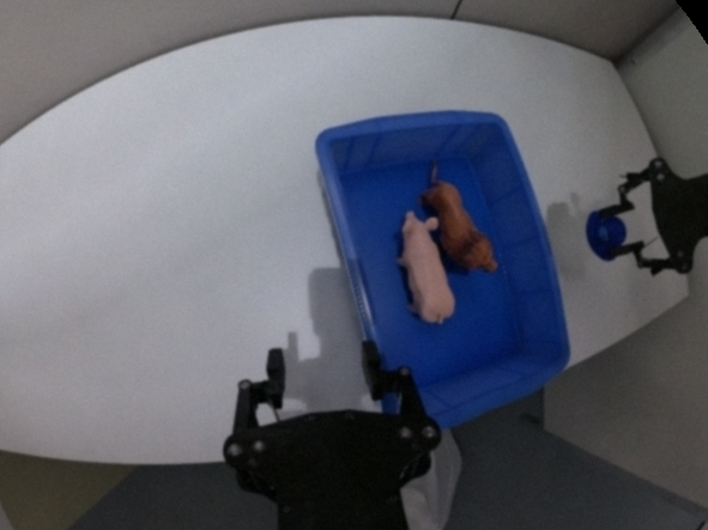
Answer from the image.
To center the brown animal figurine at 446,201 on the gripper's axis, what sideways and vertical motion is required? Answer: right: 10.8 cm, up: 7.3 cm
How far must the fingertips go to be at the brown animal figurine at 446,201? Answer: 16.4 cm
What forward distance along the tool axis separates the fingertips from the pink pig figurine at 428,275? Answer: 7.0 cm
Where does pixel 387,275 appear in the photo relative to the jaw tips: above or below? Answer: above
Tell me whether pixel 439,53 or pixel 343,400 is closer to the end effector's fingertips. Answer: pixel 343,400
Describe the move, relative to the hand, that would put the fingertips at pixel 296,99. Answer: left: 1.4 cm, up: 16.5 cm, forward: 22.1 cm
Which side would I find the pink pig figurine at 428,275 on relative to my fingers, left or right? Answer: right
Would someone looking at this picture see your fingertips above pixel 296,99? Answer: no
